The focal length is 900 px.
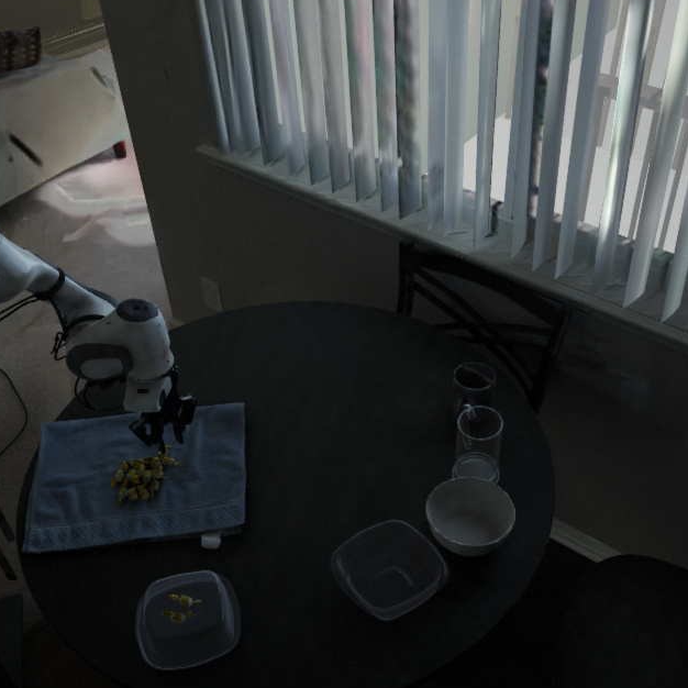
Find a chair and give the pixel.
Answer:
[507,288]

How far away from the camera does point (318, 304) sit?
2.21 metres

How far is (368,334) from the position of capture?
2.12 metres

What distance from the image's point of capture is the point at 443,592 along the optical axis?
1.58 meters

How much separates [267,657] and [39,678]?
1.08 meters

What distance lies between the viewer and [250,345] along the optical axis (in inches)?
82.90

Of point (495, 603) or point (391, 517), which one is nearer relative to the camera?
point (495, 603)

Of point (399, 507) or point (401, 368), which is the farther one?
point (401, 368)

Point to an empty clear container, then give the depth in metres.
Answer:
(380, 576), 1.611 metres

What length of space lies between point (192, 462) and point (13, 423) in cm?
141.0

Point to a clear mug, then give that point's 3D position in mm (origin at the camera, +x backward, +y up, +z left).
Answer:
(481, 425), at (-1740, -160, -270)

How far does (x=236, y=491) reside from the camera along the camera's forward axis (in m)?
1.77

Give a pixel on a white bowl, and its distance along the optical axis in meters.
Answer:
(475, 521), 1.685 meters

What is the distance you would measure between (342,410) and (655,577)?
770mm

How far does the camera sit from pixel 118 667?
1506 millimetres

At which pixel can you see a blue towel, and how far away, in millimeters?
(215, 456), 1839 millimeters

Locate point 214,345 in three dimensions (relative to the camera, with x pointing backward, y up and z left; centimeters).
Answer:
(-211.1, -0.4, 30.2)

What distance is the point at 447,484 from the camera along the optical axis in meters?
1.67

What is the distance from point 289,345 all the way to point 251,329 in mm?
114

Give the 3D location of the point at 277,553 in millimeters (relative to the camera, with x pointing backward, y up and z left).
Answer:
(-1663, -389, 123)

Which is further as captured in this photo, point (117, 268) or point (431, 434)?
point (117, 268)

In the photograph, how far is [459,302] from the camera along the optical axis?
2.20m
